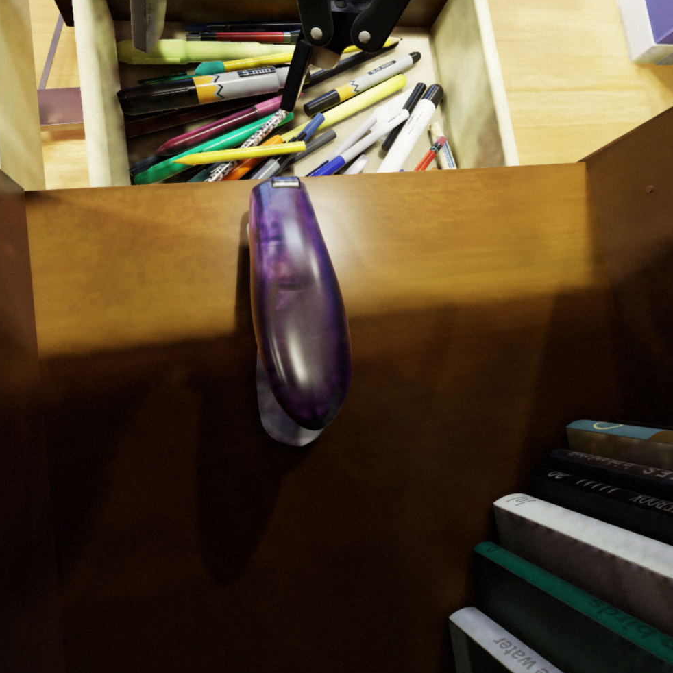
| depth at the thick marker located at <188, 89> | 13 in. |
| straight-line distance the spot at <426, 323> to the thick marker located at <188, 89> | 10 in. |
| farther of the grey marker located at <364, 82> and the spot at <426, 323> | The grey marker located at <364, 82>. |
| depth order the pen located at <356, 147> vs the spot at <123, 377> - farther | The pen located at <356, 147>. |
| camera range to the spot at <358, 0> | 7 in. |
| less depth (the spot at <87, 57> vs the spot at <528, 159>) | The spot at <87, 57>. |
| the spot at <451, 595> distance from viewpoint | 10 in. |
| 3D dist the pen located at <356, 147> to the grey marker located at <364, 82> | 3 in. |
